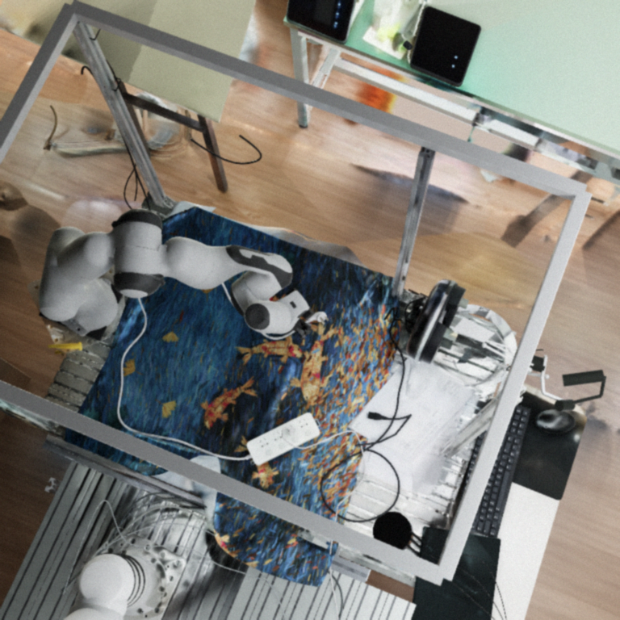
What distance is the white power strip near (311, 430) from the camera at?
2.77 m
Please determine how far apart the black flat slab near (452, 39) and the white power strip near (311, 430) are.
1.35 m
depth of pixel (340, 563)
2.62 m
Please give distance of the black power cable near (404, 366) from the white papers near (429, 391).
0.10 m
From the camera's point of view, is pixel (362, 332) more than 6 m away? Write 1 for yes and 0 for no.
0
